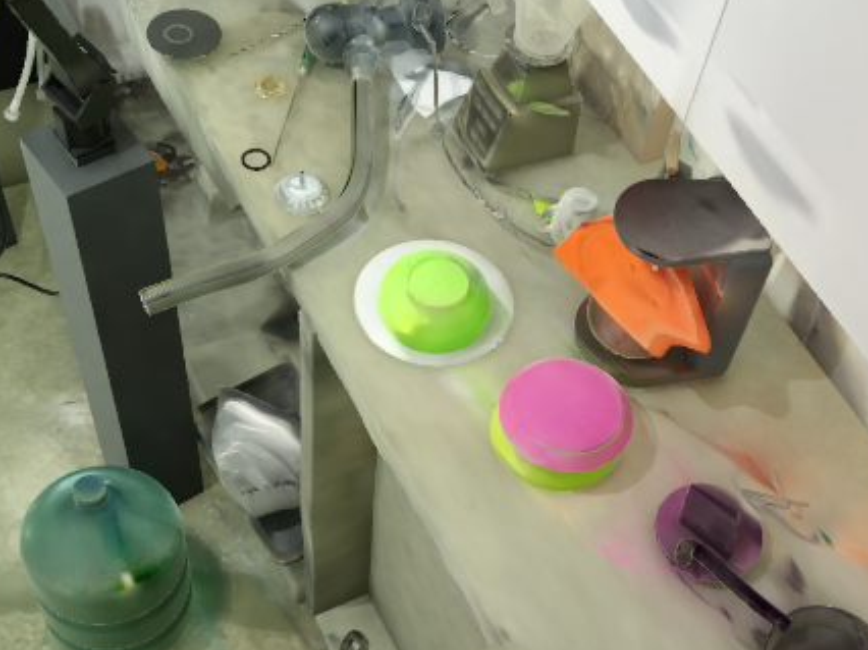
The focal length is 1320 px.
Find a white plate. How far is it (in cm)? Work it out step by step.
Pixel: (500, 288)
Edges: (352, 303), (513, 303)
Span in the image = 513 - 352 = 161 px
Actual span ~ 22.6 cm
Depth = focal length * actual span / span in the image = 1320 * 22.6 / 161 = 185.3 cm
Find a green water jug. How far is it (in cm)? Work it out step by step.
Pixel: (125, 614)
Edges: (34, 592), (185, 542)
Span in the image = sqrt((185 - 34)**2 + (592 - 542)**2) = 159 px
Actual span ~ 26.0 cm
Depth = focal length * actual span / span in the image = 1320 * 26.0 / 159 = 215.8 cm
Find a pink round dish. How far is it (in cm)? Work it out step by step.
Pixel: (563, 416)
Edges: (499, 415), (633, 415)
Span in the image = 633 - 499 = 134 px
Actual span ~ 17.6 cm
Depth = focal length * actual span / span in the image = 1320 * 17.6 / 134 = 173.4 cm
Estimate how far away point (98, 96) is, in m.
1.809
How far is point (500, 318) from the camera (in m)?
1.846
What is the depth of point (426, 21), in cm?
201.1
